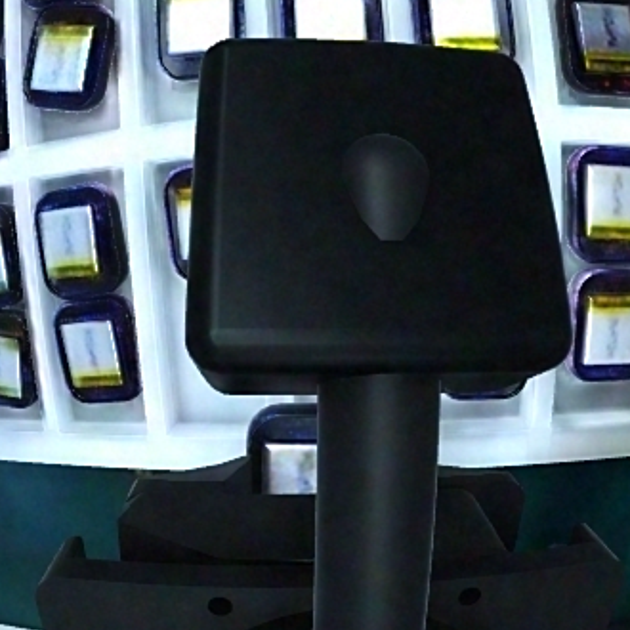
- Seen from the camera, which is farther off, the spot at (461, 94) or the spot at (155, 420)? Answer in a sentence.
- I'd go with the spot at (155, 420).
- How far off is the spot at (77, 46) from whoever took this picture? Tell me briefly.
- 206mm from the camera.
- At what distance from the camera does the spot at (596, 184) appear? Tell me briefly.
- Close to 205mm.
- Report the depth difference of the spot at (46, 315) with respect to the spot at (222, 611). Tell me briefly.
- by 154mm
